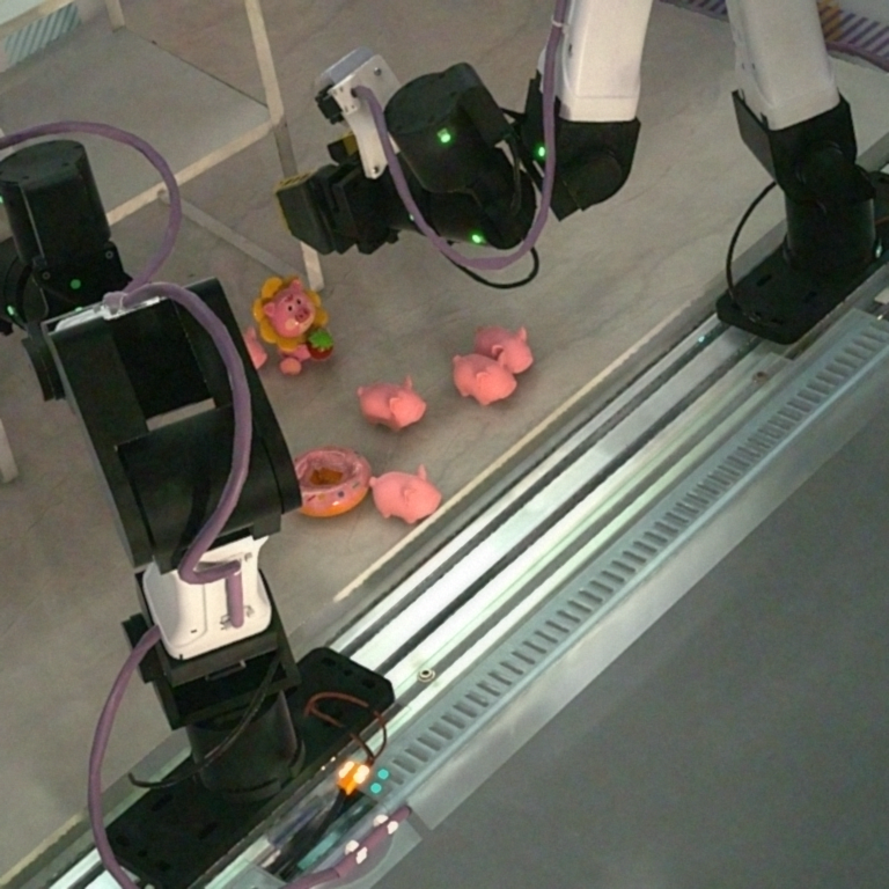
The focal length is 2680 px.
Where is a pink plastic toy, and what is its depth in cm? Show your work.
Location: (390, 406)
Opposite edges: (363, 413), (420, 397)
Size in the image = sqrt((420 - 363)^2 + (413 - 397)^2) = 59 px
Actual size ≈ 4.2 cm
Distance from the camera = focal length * actual size / size in the image = 2680 * 4.2 / 59 = 190.8 cm
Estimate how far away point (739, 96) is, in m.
1.875
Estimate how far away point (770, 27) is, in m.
1.792
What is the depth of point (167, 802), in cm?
163.0
